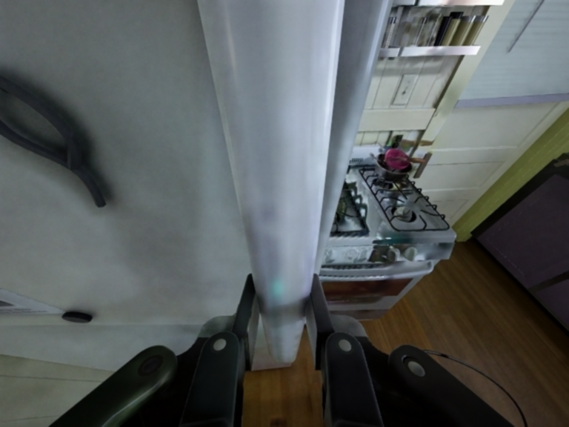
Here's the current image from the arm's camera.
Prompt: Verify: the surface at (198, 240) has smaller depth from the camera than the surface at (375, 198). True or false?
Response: True

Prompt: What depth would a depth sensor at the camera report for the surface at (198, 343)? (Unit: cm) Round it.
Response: 7 cm

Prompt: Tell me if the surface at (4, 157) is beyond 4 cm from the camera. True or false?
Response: True

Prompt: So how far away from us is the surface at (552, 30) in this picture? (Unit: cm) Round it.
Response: 80 cm

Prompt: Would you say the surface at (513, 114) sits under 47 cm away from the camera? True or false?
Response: False

